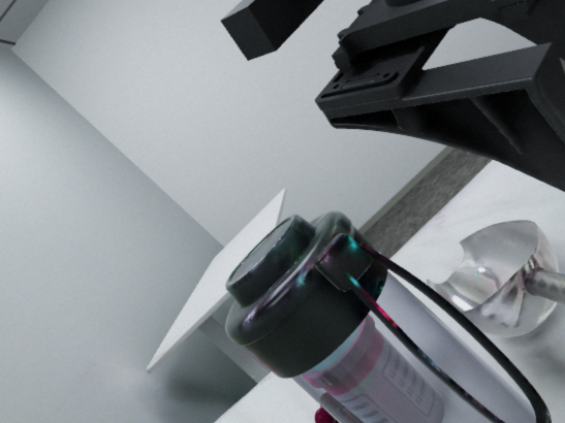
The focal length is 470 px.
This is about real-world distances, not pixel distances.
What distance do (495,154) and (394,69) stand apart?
59mm

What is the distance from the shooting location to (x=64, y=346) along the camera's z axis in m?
1.663

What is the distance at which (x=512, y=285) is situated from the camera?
323 millimetres

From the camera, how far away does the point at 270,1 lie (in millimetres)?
236

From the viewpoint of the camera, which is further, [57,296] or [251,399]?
[57,296]

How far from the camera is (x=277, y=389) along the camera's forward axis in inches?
25.64

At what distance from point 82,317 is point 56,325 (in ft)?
0.456

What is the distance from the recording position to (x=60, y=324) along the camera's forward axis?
67.99 inches

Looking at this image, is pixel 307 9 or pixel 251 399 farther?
pixel 251 399

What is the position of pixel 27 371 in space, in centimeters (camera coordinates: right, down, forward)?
(-79.5, 50.1, 147.0)

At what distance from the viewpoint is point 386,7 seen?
0.691 ft

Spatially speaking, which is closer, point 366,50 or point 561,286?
point 366,50

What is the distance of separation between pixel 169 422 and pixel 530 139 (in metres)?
1.852

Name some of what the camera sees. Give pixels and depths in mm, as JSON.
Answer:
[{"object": "clear container", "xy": [359, 371], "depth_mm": 199}, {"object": "silver metal scoop", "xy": [483, 289], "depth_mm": 429}]

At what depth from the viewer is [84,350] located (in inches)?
67.65

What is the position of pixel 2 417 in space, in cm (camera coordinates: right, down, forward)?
(-77.2, 56.9, 130.1)

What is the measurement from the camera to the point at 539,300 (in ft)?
1.079

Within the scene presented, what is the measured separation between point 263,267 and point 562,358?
23.9cm
